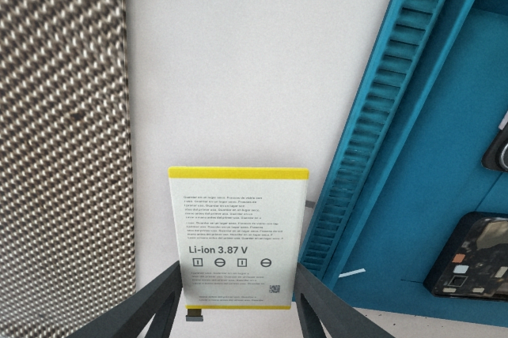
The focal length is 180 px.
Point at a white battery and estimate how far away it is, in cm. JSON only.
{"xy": [251, 240], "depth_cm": 9.1}
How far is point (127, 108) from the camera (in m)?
0.10
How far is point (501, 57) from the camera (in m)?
0.09
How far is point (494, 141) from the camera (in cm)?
10.5
